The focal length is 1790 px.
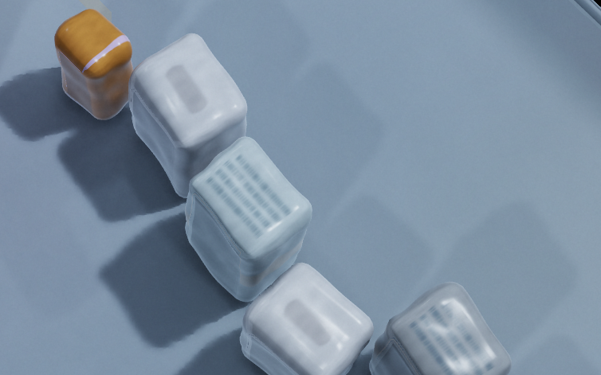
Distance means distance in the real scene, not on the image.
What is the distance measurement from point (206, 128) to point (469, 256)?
0.259 metres

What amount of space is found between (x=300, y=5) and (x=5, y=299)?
32.7 centimetres

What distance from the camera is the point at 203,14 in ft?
4.612

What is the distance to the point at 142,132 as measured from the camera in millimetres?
1323

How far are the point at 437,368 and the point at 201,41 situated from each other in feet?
0.929

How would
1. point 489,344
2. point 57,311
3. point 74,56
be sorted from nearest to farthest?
point 489,344
point 74,56
point 57,311

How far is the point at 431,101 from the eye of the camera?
1.400 metres

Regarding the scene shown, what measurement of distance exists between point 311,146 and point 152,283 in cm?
16.3

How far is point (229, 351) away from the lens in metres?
1.343

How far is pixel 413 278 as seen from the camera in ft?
4.477

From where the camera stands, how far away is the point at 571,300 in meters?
1.368

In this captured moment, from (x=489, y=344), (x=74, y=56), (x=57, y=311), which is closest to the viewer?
(x=489, y=344)

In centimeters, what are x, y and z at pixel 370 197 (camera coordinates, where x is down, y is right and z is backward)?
(0.8, 5.4, -137.8)

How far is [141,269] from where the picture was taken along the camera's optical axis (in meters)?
1.354

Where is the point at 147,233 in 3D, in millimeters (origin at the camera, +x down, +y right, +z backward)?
(35, -116, -1361)

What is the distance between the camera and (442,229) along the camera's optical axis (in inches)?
54.14

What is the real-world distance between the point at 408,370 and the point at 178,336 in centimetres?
22.1

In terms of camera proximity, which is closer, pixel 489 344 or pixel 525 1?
pixel 489 344

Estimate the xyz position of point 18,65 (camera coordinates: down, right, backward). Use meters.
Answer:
(-0.095, -0.219, -1.387)

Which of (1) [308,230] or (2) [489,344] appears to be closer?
(2) [489,344]

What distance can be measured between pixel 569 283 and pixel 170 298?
30.5cm

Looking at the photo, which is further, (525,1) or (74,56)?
(525,1)

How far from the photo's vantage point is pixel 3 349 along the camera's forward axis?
1333mm
